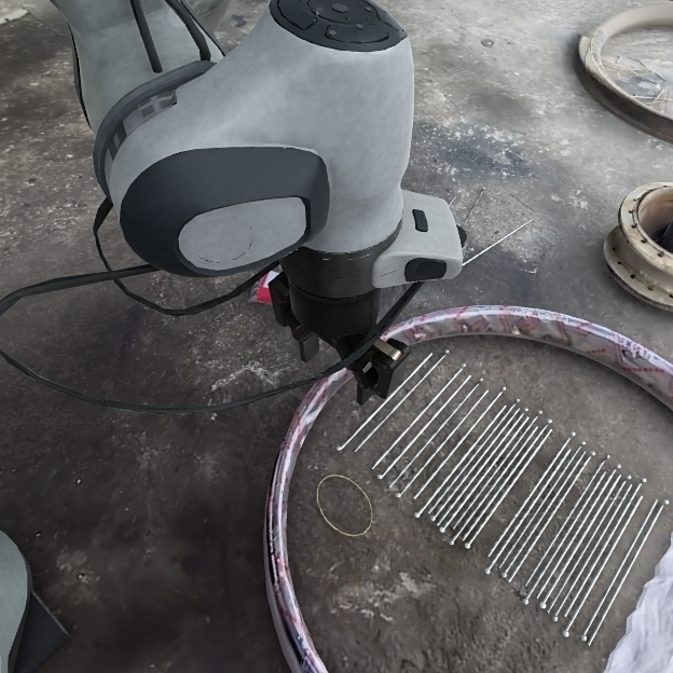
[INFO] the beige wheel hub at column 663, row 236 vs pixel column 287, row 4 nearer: pixel column 287, row 4
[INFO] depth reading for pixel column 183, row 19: 304 millimeters
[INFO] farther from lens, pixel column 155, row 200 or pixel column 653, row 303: pixel column 653, row 303
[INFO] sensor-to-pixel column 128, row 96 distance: 305 millimeters
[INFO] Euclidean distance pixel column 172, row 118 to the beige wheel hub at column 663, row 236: 625 millimeters
